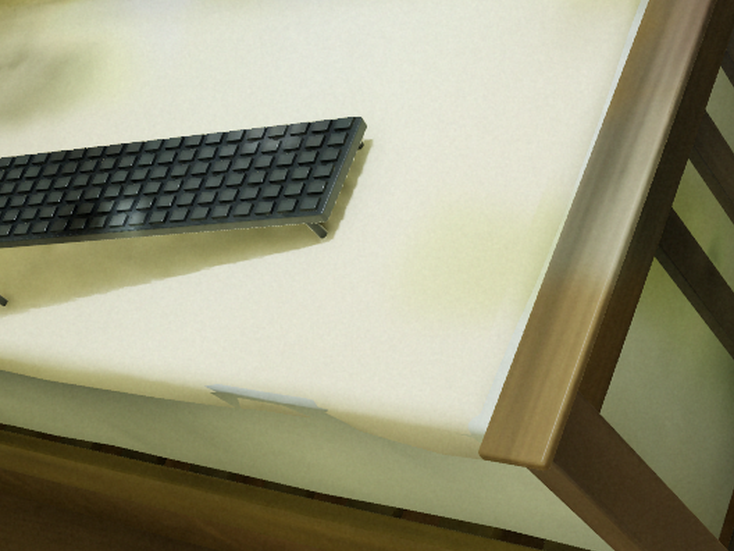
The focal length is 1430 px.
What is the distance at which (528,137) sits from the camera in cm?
139.5

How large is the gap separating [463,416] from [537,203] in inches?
8.62

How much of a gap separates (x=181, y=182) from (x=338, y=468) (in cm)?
35.2

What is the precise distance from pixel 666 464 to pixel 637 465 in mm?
125

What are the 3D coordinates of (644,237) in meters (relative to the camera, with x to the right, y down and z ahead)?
(0.226, -0.031, 1.178)

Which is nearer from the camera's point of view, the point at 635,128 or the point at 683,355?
the point at 635,128

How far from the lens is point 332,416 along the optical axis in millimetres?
1389

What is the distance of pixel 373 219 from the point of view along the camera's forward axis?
145.5 cm

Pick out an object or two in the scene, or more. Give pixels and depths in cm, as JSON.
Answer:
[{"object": "keyboard", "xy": [103, 191], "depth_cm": 157.9}]

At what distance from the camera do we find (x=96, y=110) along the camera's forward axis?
1867 mm

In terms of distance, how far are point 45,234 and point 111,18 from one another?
1.616 feet

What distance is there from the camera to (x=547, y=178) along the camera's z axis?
1354 millimetres

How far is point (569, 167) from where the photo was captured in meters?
1.35

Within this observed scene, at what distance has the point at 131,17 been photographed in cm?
193.8

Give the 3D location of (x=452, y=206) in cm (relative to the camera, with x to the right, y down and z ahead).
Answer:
(8.3, -6.7, 140.0)

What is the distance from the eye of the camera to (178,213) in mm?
1514

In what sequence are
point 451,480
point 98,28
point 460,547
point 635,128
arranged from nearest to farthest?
point 635,128 < point 451,480 < point 460,547 < point 98,28

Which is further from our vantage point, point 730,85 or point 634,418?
point 730,85
